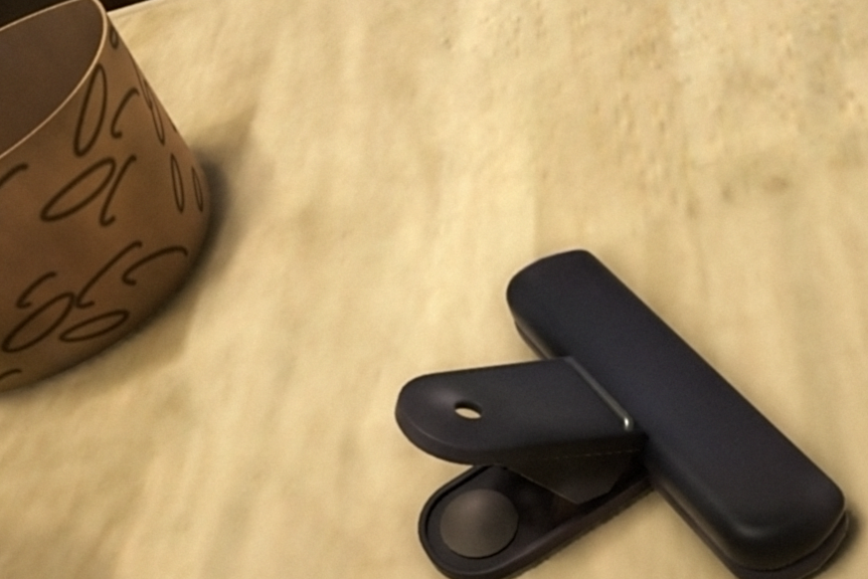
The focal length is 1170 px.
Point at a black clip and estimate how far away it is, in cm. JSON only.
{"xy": [607, 362], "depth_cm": 22.2}
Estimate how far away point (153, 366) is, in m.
0.288
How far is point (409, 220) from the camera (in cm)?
29.4
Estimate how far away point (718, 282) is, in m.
0.245
